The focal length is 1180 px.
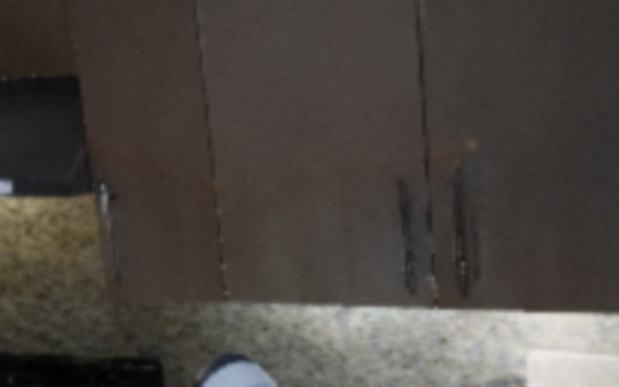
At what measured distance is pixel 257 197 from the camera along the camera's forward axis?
220.5 cm

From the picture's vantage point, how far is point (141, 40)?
2.163m

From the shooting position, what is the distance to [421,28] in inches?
80.19

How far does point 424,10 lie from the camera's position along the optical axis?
2.026m

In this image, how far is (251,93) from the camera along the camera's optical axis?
214.5 cm

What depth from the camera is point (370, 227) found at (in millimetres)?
2170

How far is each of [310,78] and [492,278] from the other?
0.475 metres

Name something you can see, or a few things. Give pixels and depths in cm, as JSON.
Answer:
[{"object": "cabinet door", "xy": [147, 64], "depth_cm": 217.5}]

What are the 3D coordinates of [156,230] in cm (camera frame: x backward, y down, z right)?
(-227.5, 7.2, -29.6)

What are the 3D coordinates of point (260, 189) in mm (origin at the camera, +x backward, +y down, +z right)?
(-2198, -9, -92)

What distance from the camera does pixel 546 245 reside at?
6.900ft

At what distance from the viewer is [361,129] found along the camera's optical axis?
2.117 meters

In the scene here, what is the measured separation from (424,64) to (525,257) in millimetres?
381

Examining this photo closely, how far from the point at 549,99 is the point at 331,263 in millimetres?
493
